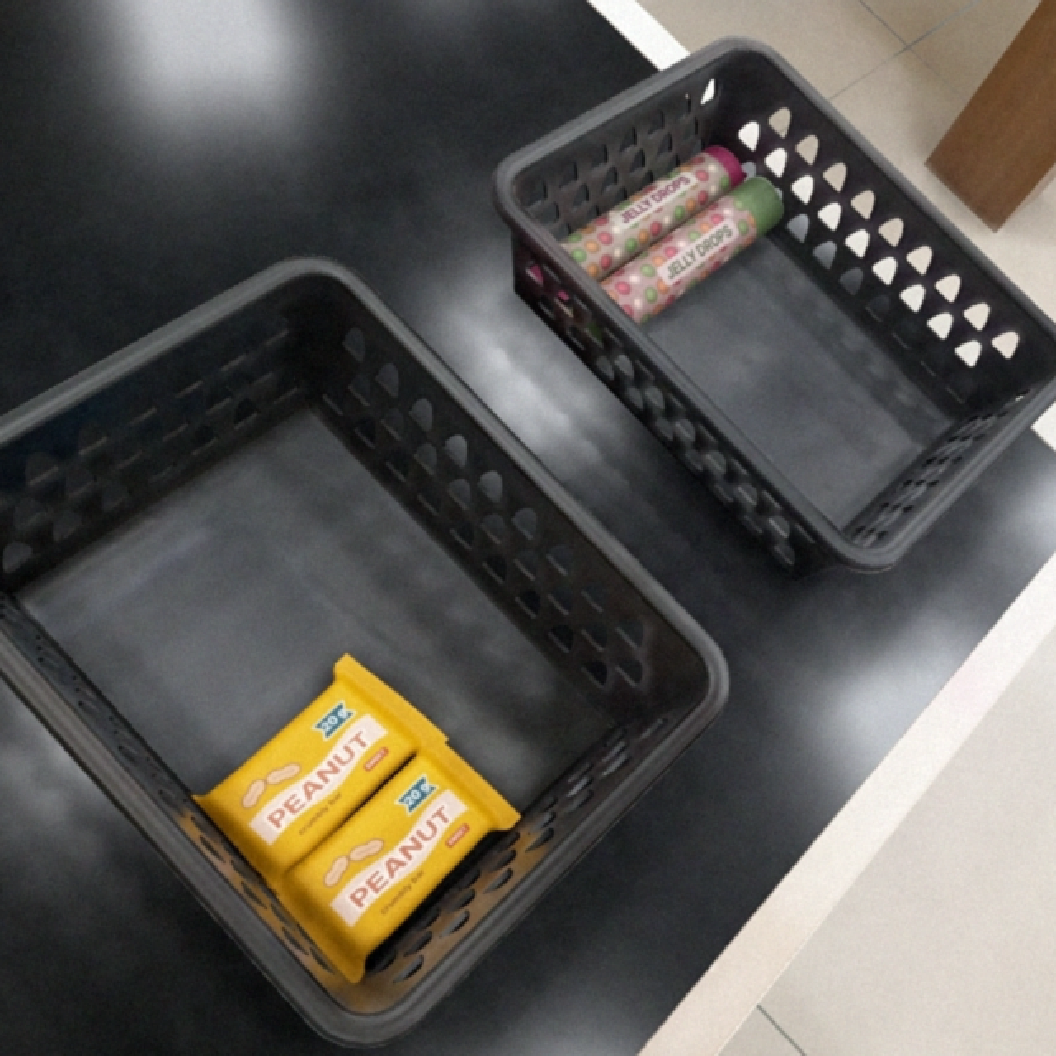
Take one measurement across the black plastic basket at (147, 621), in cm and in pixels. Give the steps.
True size ≈ 19.9 cm
Opposite edges: (94, 364), (557, 884)
Size in the image = √((557 − 94)² + (884 − 364)²) = 696 px
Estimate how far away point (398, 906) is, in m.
0.36
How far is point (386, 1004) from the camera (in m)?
0.31
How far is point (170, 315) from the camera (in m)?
0.43
